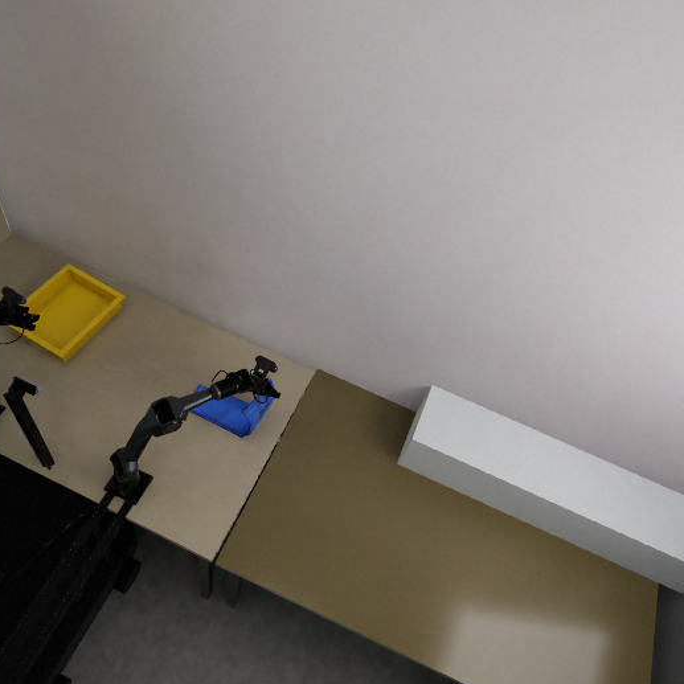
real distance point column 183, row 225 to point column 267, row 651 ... 1.78 m
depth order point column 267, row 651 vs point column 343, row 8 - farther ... point column 267, row 651
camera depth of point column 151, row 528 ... 2.02 m
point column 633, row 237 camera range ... 1.56 m
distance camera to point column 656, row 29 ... 1.22 m
